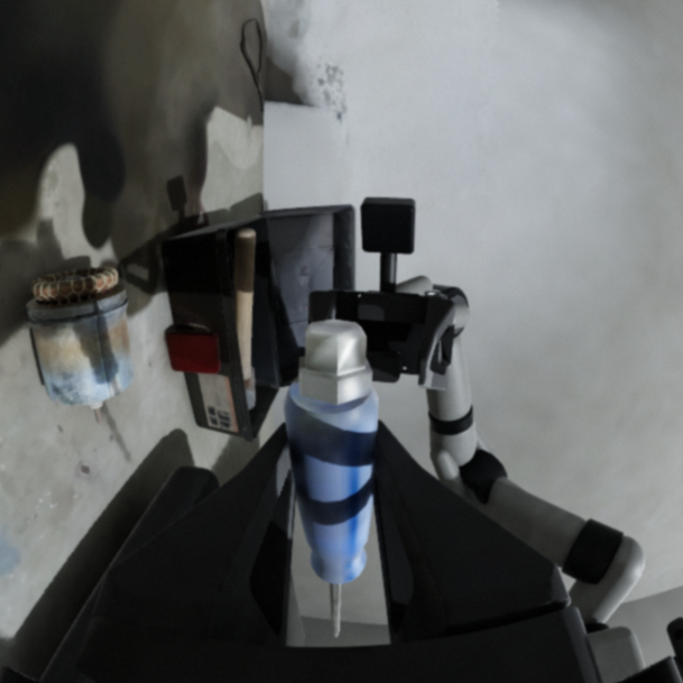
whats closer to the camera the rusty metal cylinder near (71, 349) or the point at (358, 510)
point at (358, 510)

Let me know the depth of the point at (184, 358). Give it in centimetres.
48.4

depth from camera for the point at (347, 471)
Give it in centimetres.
9.6

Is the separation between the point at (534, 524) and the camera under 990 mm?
Yes.

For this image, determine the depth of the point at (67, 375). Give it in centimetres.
23.5

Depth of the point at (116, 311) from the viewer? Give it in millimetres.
256

